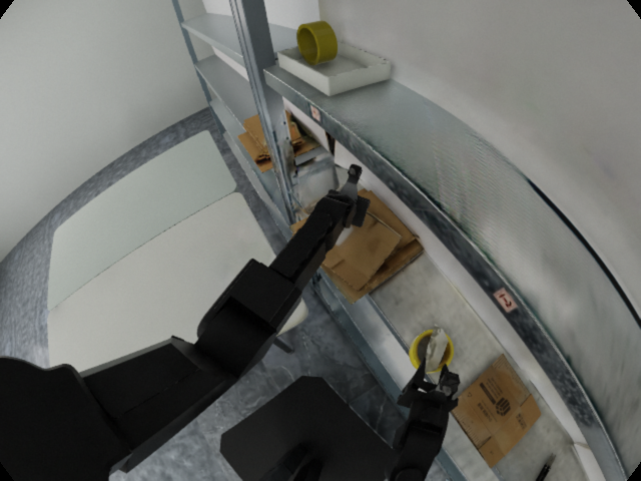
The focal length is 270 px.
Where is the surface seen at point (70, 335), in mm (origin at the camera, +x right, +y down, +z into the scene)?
(-1070, 405, 742)

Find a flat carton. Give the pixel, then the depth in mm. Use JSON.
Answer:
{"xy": [400, 257], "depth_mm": 659}

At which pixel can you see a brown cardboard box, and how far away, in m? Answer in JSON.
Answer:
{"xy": [489, 401], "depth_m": 0.441}

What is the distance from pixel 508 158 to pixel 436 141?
4.28 inches

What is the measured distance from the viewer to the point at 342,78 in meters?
0.375

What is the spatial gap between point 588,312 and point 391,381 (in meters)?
1.208

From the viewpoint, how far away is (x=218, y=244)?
0.914 m

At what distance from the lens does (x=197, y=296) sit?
81.3 centimetres

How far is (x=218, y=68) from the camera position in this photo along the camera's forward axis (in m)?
1.548

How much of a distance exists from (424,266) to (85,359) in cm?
125.3

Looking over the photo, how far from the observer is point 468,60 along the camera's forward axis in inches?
10.49

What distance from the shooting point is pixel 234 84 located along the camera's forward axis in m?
1.331

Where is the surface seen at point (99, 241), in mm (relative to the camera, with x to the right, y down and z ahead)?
(-1067, 2, 990)

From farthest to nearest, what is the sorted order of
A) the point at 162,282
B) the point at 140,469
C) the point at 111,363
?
1. the point at 140,469
2. the point at 162,282
3. the point at 111,363

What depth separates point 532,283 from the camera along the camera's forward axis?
0.204 metres

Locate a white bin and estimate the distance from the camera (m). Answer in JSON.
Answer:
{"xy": [362, 64], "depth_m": 0.454}

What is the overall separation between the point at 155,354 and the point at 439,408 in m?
0.436

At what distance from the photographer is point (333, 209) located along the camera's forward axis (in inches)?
20.87

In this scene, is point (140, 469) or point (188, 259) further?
point (140, 469)

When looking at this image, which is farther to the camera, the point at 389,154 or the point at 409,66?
the point at 409,66
